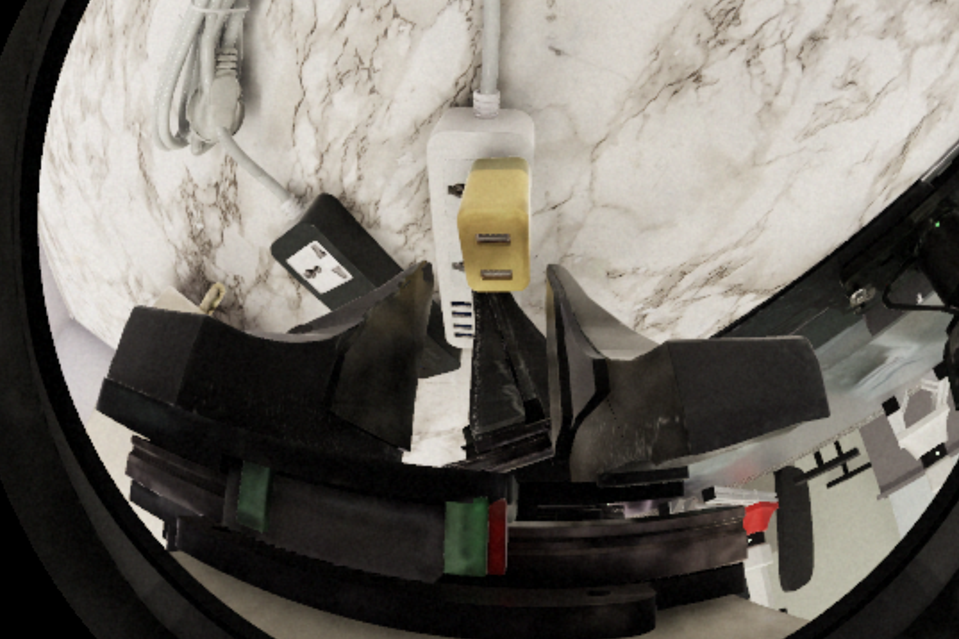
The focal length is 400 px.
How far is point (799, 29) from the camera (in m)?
0.146
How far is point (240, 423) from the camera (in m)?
0.042
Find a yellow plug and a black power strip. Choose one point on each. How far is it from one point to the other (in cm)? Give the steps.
Yellow plug: pixel (500, 200), depth ≈ 14.2 cm
Black power strip: pixel (308, 256), depth ≈ 21.1 cm
Difference in the image plane ≈ 12.5 cm
Depth difference = 21.1 − 14.2 = 6.9 cm
Total distance = √(difference in the image plane² + depth difference²) = √(12.5² + 6.9²) = 14.3 cm
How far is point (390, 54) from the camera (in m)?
0.164
